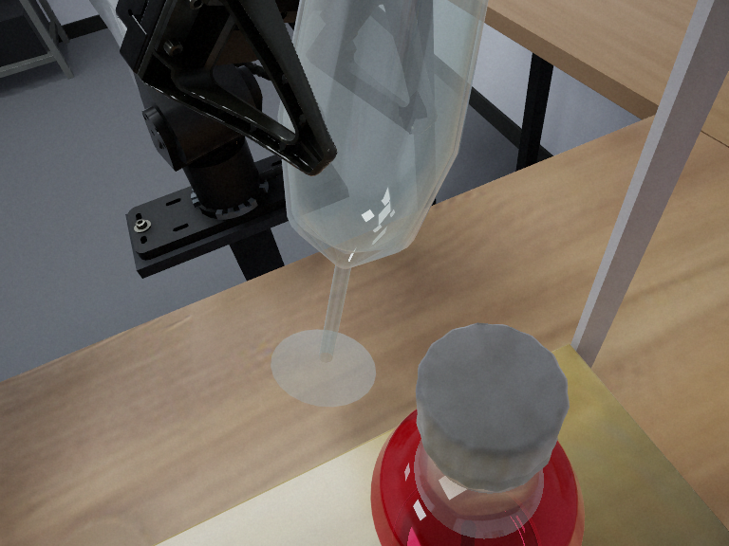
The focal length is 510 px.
hey which is further back, pixel (518, 21) or pixel (70, 218)
Tell me briefly. I think pixel (70, 218).
depth of pixel (2, 233)
A rough figure will do. Tell me briefly. About 1.7 m.
Distance of pixel (64, 289) relative to pixel (158, 220)? A rough figure will do. Tell me briefly. About 1.2 m.
